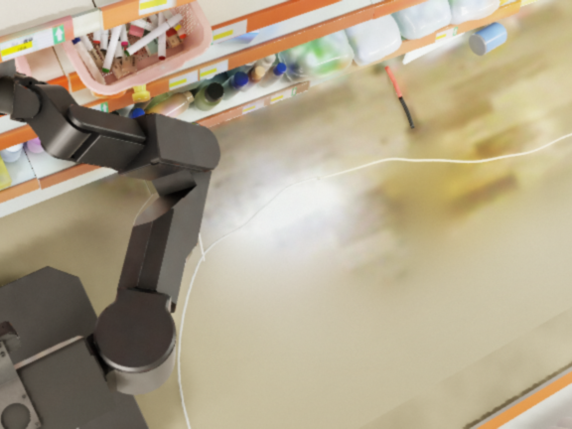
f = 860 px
distance from camera to the spot at (71, 2)? No need to be exact.
Answer:
about 124 centimeters
Tell me whether the spot at (84, 29) is closer to the camera than the bottle seen at (239, 80).
Answer:
yes
The white marker seen at (94, 72) to the spot at (84, 29), how far? No need to be exact.
Answer:
about 31 centimeters
what depth is the white marker seen at (94, 72) at
No need to be exact.
Answer:
about 156 centimeters
what depth is the spot at (235, 74) at
No need to be exact.
Answer:
about 250 centimeters
Please tell me whether the spot at (344, 48) or the spot at (148, 224) is farther from the camera.
Answer:
the spot at (344, 48)
